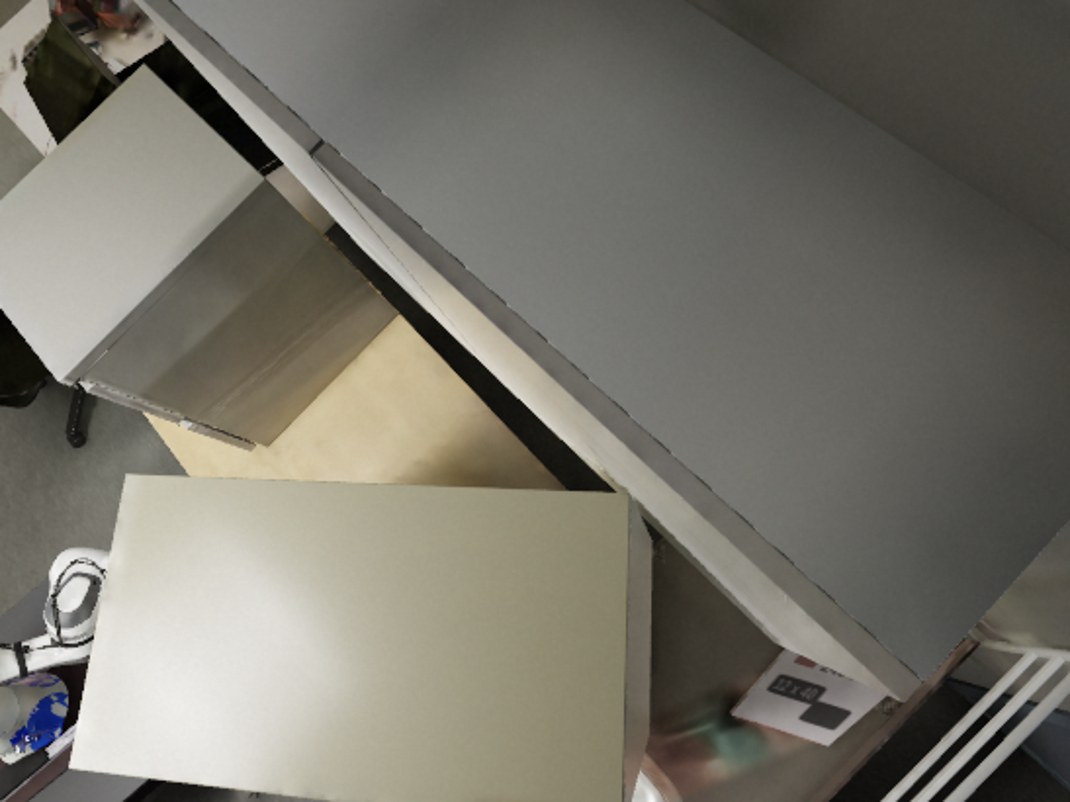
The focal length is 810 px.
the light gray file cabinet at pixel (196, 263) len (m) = 0.76
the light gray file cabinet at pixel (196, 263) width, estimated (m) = 0.47
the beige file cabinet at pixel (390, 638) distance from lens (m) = 1.01
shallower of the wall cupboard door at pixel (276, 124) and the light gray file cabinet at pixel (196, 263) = wall cupboard door
